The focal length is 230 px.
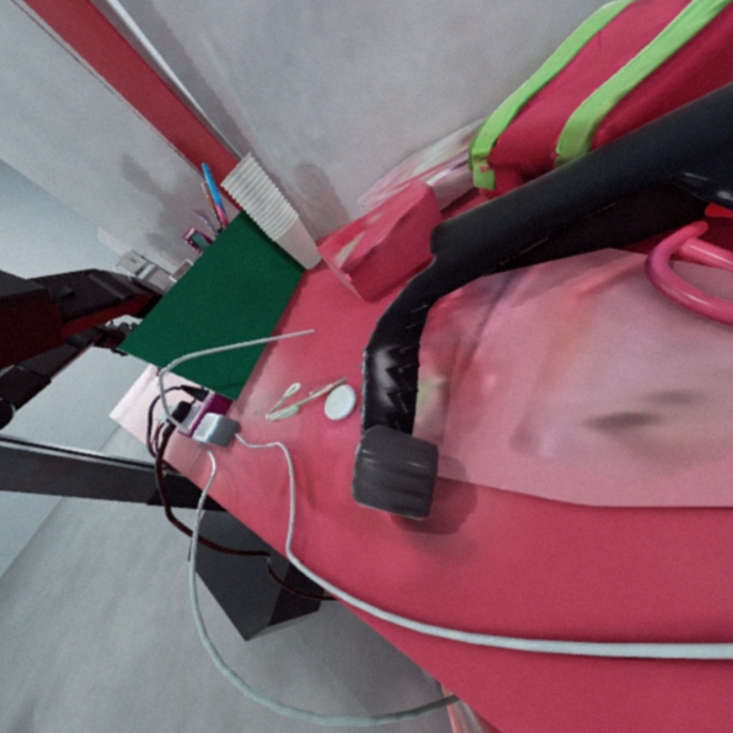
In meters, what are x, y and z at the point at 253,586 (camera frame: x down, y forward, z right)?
(0.680, 0.708, -0.346)

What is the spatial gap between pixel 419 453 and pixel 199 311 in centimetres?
39.4

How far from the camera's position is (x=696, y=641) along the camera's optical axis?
3.20 inches

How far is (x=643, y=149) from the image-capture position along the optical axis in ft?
0.486

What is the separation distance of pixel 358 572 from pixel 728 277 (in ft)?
0.941

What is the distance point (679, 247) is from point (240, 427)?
46.0 centimetres

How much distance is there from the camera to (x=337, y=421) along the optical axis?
0.782 ft

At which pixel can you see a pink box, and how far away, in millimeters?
(395,224), 265 millimeters

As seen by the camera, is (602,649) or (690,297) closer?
(602,649)

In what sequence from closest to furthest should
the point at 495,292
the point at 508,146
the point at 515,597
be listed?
the point at 515,597 → the point at 495,292 → the point at 508,146

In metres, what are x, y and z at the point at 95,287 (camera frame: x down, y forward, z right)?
(-0.138, 0.411, -0.468)

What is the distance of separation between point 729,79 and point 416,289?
0.276m

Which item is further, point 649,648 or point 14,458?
point 14,458

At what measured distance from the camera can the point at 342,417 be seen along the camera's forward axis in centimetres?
23.2

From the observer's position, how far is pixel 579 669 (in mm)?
91

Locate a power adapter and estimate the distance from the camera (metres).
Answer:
(220, 427), 0.318 metres

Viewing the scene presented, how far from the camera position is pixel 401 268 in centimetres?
30.2

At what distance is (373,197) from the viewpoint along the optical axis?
0.405 meters

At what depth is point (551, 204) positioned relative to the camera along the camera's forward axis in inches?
6.66
